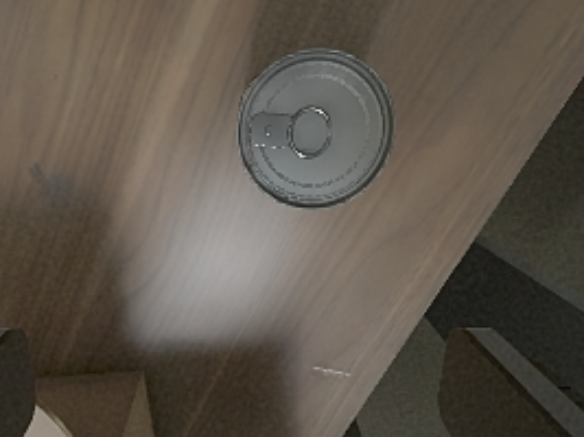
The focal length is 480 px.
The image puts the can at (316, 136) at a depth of 207 millimeters.
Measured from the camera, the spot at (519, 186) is 1269 millimeters away.
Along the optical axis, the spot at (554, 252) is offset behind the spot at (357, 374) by 974 millimeters.
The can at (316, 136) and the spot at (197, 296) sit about 165 millimeters from each other.
